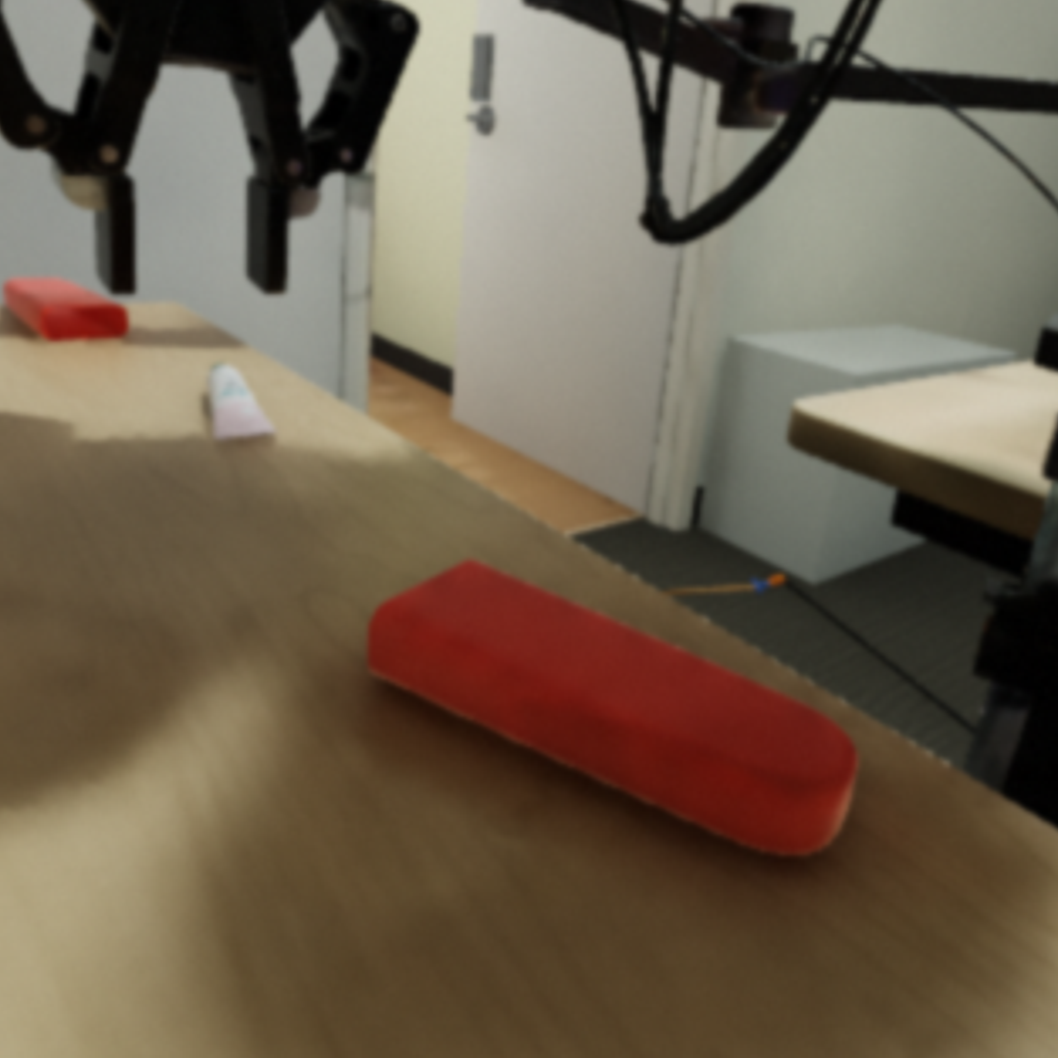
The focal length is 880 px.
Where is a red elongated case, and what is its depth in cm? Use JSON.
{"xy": [785, 768], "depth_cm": 17.5}
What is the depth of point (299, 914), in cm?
15.0
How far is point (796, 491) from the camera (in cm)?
206.8
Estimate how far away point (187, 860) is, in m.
0.158
